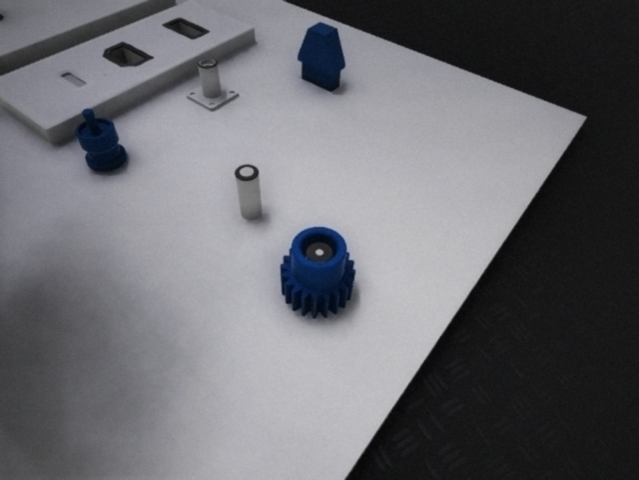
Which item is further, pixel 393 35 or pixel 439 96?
pixel 393 35

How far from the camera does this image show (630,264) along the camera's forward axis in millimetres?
157

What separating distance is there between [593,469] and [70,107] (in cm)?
21.5

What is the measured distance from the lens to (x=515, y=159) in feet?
0.597

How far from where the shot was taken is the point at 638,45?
0.264 meters

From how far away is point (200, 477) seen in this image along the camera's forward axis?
0.338ft

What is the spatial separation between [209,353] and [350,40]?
0.627 ft

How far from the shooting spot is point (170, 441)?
0.108 m

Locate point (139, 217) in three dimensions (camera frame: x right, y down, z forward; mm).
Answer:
(-63, -8, 154)

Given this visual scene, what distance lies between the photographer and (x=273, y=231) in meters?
0.152

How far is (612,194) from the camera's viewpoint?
180mm

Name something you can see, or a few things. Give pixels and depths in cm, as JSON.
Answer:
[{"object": "blue block", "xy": [316, 65], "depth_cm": 20.3}]

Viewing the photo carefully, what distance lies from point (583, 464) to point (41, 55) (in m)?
0.272

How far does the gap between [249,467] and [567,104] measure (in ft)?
0.720

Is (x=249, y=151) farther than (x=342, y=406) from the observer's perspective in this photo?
Yes

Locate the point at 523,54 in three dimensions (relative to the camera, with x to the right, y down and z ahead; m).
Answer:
(0.117, -0.106, 0.253)

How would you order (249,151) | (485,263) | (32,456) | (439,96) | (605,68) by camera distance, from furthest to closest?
(605,68), (439,96), (249,151), (485,263), (32,456)

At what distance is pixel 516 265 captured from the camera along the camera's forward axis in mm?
155
